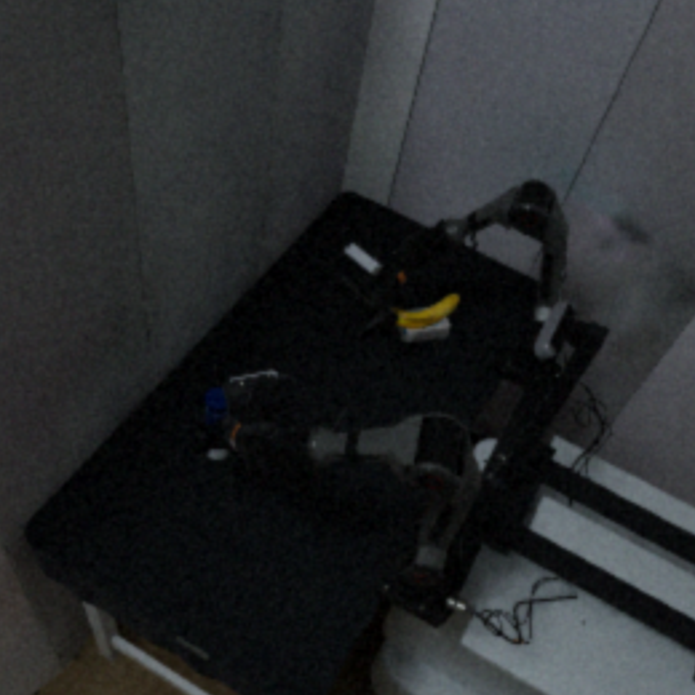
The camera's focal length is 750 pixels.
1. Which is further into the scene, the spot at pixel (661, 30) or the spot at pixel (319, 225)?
the spot at pixel (319, 225)
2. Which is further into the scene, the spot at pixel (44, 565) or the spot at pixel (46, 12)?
the spot at pixel (44, 565)
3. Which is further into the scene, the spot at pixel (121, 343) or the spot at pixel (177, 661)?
the spot at pixel (177, 661)
